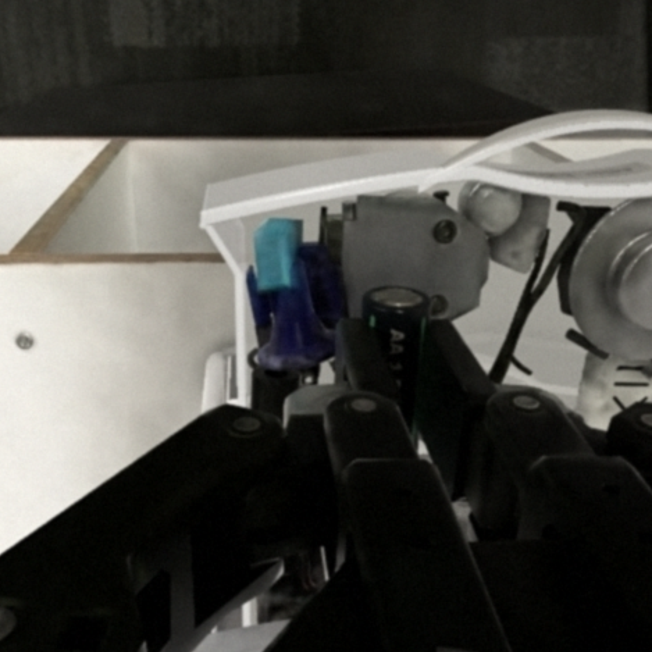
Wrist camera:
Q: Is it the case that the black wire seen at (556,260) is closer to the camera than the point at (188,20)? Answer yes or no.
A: Yes.
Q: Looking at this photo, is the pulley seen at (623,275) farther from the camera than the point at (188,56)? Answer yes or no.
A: No.
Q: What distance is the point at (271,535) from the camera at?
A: Roughly 0.117 metres.
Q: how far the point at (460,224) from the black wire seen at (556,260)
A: Roughly 0.032 metres.
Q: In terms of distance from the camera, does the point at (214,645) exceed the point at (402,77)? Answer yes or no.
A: No.
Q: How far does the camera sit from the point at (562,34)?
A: Roughly 1.118 metres.
